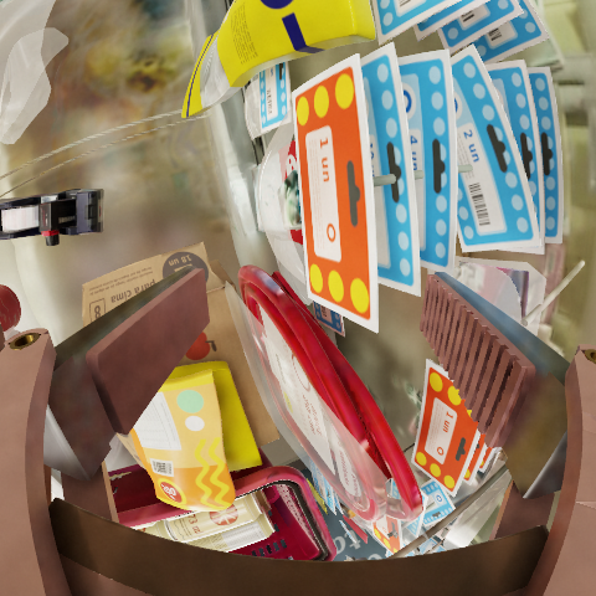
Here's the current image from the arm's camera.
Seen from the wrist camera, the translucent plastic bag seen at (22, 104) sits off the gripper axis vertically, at 14.4 centimetres up.
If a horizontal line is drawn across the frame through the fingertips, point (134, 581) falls below it.
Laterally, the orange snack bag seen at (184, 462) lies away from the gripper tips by 13.2 centimetres to the left.
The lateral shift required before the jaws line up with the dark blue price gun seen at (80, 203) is 23.8 centimetres to the left.
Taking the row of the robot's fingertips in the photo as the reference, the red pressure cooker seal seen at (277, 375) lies below it.
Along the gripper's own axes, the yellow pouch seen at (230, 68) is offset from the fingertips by 5.2 centimetres to the left, 11.1 centimetres up and 7.6 centimetres forward.
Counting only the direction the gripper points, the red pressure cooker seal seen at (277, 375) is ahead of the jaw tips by 3.6 centimetres.
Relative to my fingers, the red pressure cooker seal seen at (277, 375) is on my left.
